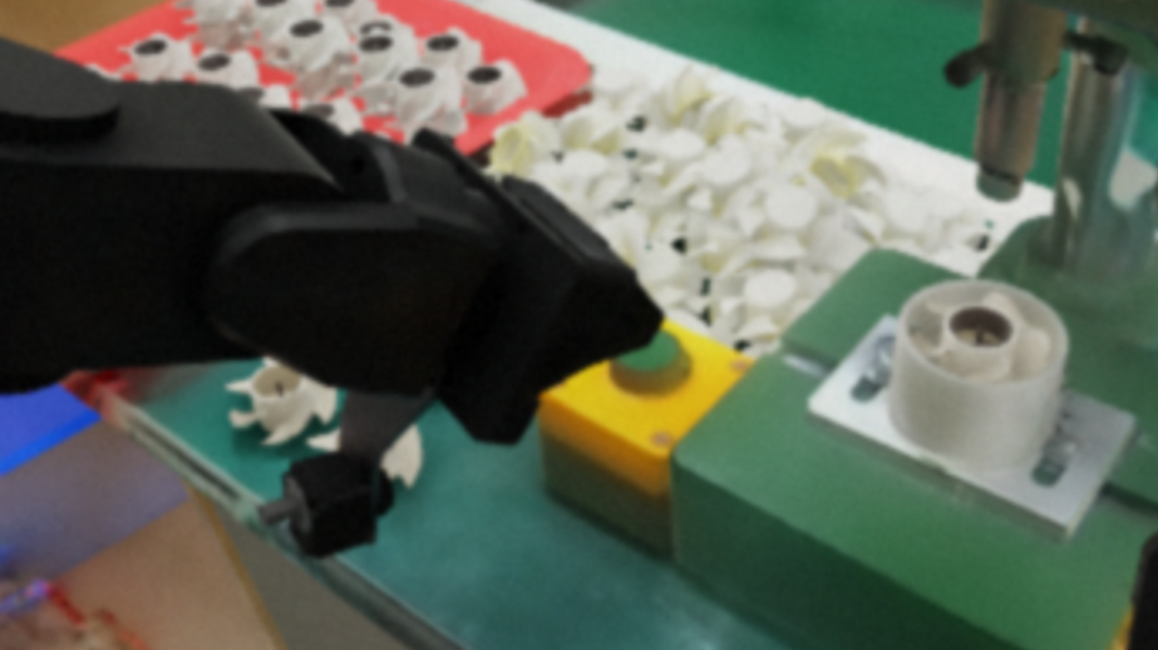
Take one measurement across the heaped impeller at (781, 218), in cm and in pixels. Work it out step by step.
True size ≈ 4.6 cm
Opposite edges: (738, 218), (840, 218)
Size in the image = 840 - 738 = 102 px
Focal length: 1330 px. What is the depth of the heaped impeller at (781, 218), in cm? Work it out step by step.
Depth = focal length * true size / size in the image = 1330 * 4.6 / 102 = 60.0 cm
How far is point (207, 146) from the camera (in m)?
0.336
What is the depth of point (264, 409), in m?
0.566
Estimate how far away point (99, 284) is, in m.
0.323
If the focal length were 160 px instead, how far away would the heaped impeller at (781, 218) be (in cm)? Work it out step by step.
Depth = focal length * true size / size in the image = 160 * 4.6 / 102 = 7.2 cm
